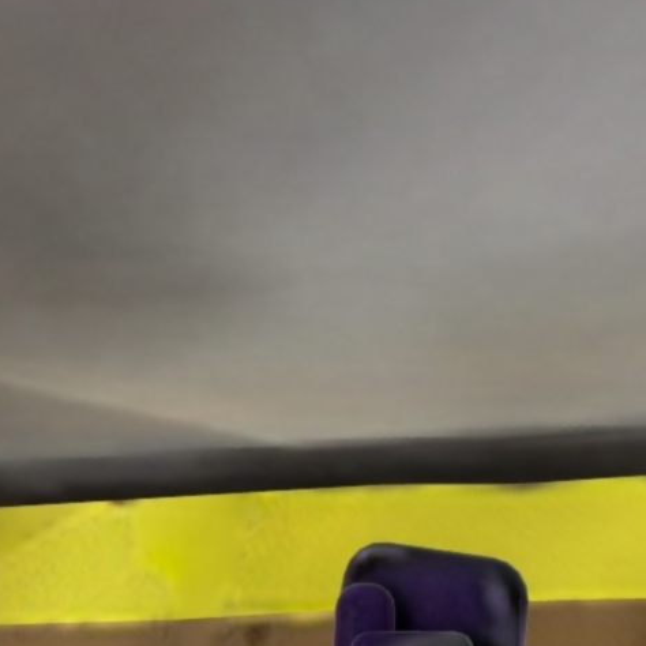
1. Are the camera and the spot at (446, 509) more than 4 inches apart? Return a boolean.
True
2. distance from the spot at (67, 26) to the spot at (142, 397)? Use a full sentence.
The distance separating the spot at (67, 26) and the spot at (142, 397) is roughly 4.0 inches.
3. The spot at (206, 556) from the spot at (645, 522), distance? Use a full sentence.
From the spot at (206, 556) to the spot at (645, 522) it is 3.8 inches.
4. Please report how much more distance separates the camera from the spot at (142, 397) than from the spot at (457, 555). Use a full sentence.
Behind the spot at (457, 555), at a greater camera distance, sits the spot at (142, 397), by 2.9 inches.
5. I'm checking: the spot at (206, 556) further than 20 inches from the camera? Return a boolean.
False
6. The spot at (446, 509) to the spot at (590, 607), how far? Use a full sentence.
A straight line from the spot at (446, 509) to the spot at (590, 607) would be 1.5 inches long.
